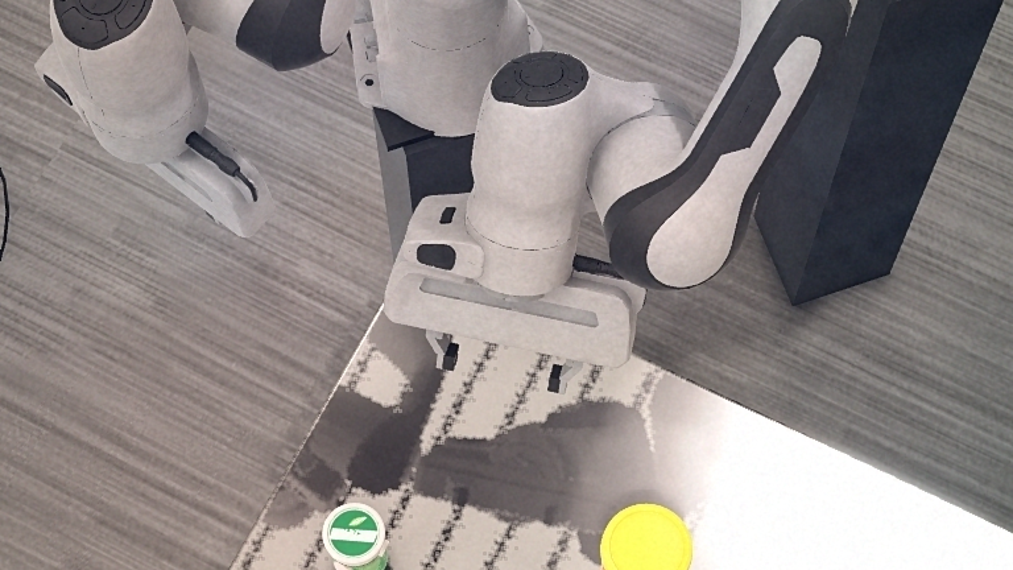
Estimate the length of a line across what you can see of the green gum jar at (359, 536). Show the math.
Actual span ≈ 5.3 cm
Edge pixels: (321, 536), (384, 536)
Span in the image = 384 - 321 = 63 px
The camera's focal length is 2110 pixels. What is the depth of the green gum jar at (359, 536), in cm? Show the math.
Distance from the camera = focal length * actual span / span in the image = 2110 * 5.3 / 63 = 177.5 cm
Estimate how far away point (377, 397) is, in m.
1.915
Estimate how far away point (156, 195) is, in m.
2.877
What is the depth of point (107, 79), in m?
1.426
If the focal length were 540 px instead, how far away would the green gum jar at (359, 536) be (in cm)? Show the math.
Distance from the camera = focal length * actual span / span in the image = 540 * 5.3 / 63 = 45.4 cm
